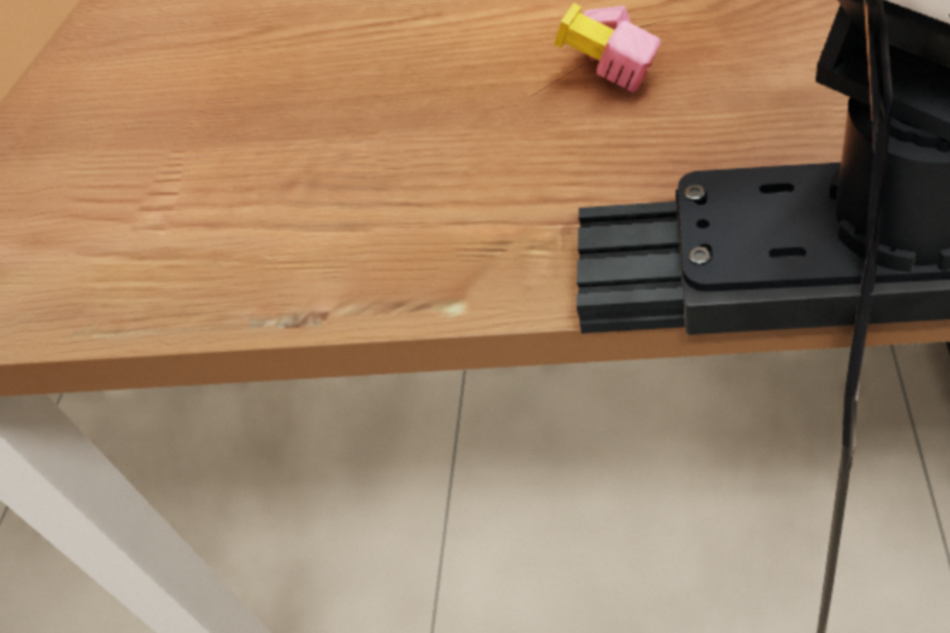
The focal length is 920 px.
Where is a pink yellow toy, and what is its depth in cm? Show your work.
Position in the image: (602, 40)
Edges: (568, 10), (650, 67)
Span in the image = sqrt((650 - 568)**2 + (67 - 10)**2) = 100 px
Actual span ~ 5.6 cm
Distance from the camera = focal length * actual span / span in the image = 920 * 5.6 / 100 = 51.5 cm
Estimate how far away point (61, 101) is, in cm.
57.1
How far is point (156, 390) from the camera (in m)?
1.342
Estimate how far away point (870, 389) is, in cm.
123.3
